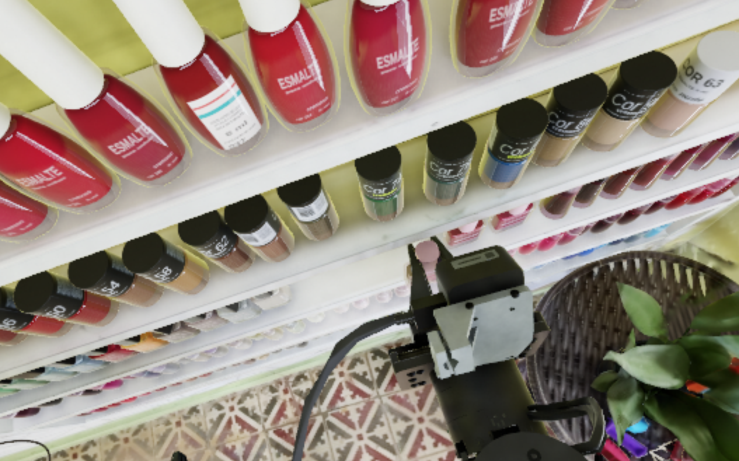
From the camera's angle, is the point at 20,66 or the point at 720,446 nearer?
the point at 20,66

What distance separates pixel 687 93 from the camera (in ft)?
0.89

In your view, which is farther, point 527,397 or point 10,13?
point 527,397

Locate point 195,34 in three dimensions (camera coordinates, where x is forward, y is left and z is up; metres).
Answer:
(0.118, 0.051, 0.056)

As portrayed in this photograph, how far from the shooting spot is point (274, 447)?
1.43 metres

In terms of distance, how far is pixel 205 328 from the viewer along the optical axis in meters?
0.42

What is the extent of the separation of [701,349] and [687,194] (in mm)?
326

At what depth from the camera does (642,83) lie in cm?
25.2

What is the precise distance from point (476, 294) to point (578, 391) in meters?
0.89

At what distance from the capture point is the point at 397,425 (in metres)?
1.44

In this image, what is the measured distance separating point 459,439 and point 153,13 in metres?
0.27

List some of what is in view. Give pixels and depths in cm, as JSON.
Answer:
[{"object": "nail polish bottle", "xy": [304, 62], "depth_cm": 13.5}, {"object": "green potted plant", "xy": [647, 367], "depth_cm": 68.2}]

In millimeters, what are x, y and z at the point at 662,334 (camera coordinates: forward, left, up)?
(782, -481, -174)

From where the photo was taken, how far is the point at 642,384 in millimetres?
836

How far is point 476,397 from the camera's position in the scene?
0.27 m

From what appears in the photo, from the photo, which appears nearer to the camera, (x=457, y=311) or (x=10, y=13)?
(x=10, y=13)

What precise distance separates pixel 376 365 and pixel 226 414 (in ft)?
1.85

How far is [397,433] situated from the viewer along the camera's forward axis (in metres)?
1.43
